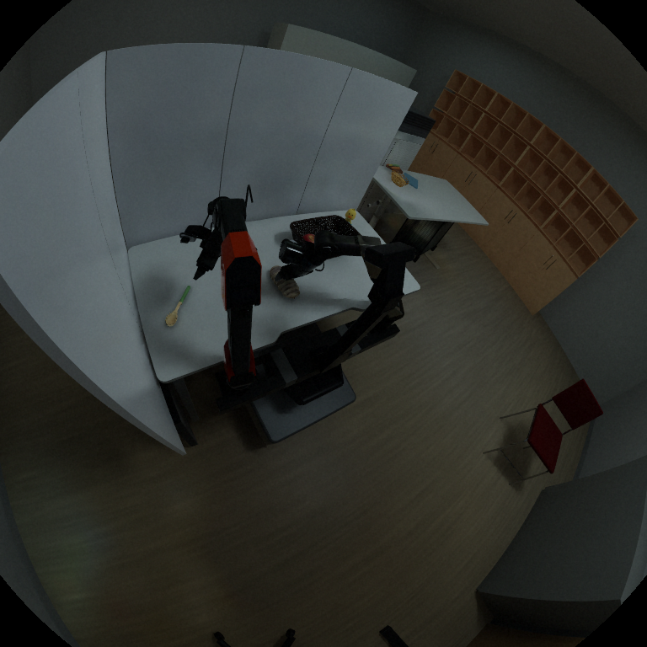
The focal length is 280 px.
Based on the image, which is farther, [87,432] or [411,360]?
[411,360]

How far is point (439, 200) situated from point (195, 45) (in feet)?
6.938

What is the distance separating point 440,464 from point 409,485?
0.290 m

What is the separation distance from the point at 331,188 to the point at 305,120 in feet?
1.416

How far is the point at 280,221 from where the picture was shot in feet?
4.113

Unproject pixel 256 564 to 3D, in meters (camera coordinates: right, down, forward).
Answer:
(-0.335, 1.208, 1.022)

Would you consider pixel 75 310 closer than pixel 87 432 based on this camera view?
Yes

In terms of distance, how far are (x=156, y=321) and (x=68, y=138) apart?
0.688 m

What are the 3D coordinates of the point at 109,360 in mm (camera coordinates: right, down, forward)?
(-280, 49, 295)

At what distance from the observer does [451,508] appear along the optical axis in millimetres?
1471

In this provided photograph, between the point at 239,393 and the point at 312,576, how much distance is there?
1.144 m

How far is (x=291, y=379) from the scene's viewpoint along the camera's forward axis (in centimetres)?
96.4

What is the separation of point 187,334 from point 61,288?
2.225ft

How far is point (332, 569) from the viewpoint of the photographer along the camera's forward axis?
3.626 ft

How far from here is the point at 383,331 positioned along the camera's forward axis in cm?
121.1

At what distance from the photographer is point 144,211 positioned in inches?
32.99

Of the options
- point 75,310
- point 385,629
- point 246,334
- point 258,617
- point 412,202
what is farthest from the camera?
point 412,202

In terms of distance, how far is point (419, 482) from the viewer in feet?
4.999

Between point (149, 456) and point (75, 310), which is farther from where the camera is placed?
point (149, 456)

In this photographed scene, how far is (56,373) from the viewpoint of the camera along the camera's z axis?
44.49 inches

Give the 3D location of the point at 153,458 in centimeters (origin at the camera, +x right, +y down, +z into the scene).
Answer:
(-87.1, 69.3, 115.1)

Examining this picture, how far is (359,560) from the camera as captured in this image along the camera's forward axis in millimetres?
1165

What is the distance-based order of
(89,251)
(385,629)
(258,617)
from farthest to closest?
(385,629) > (258,617) > (89,251)
